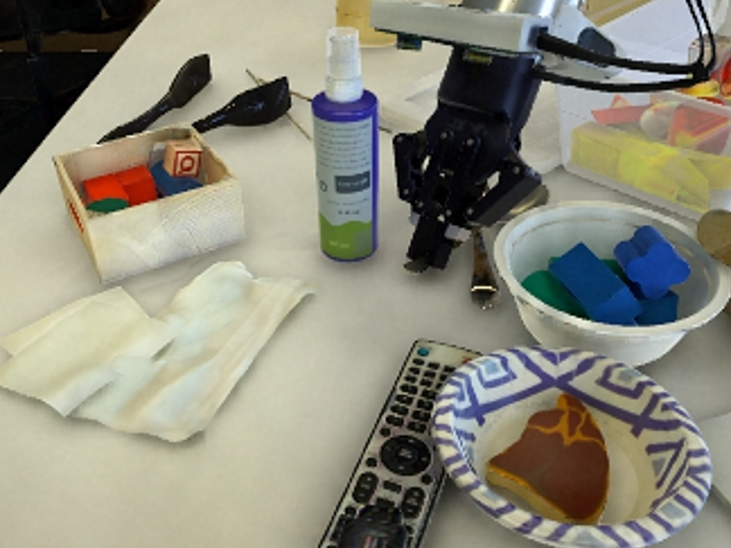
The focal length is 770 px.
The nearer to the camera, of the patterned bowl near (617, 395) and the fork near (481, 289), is the patterned bowl.
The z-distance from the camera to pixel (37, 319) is 60 cm.
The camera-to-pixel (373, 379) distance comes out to 54 cm.
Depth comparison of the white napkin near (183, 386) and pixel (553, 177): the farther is pixel (553, 177).
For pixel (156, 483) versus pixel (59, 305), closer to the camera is pixel (156, 483).
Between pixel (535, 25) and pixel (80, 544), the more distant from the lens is pixel (535, 25).
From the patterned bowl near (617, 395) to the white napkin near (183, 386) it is 28 cm.
